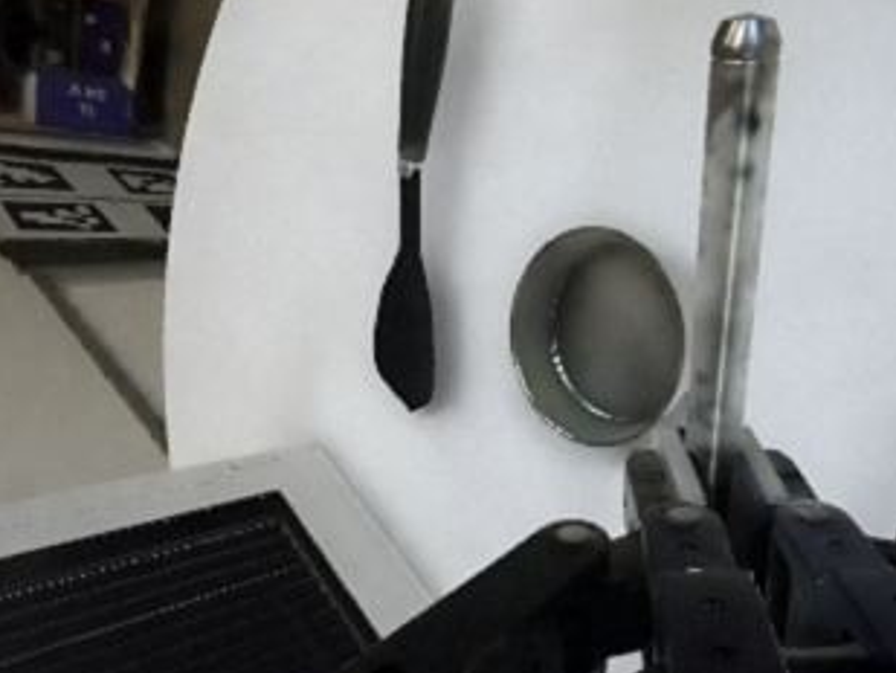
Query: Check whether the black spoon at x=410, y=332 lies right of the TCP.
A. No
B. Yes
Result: A.
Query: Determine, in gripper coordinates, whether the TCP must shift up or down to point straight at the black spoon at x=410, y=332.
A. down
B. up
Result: A.
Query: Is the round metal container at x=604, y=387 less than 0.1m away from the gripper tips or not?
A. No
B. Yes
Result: A.
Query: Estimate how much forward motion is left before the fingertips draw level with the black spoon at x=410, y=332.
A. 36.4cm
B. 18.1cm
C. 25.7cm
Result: C.
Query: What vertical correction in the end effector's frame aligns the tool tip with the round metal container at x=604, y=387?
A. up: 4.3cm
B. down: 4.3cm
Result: B.
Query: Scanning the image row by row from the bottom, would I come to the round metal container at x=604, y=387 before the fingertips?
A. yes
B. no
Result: B.
